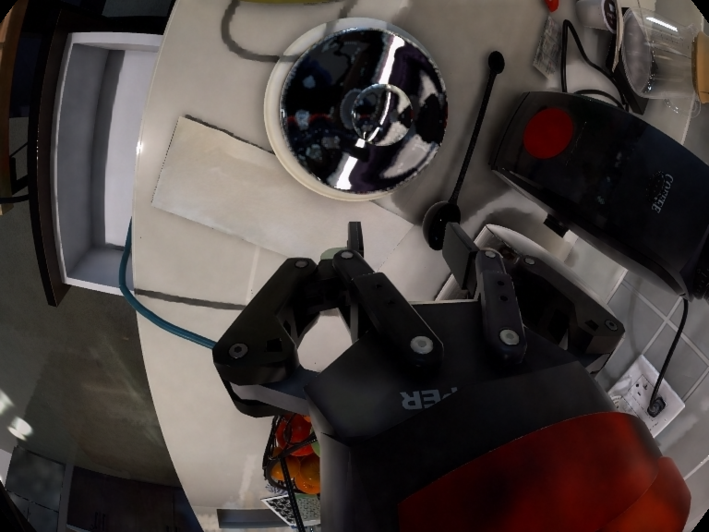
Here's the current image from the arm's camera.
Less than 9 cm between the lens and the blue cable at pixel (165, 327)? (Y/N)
N
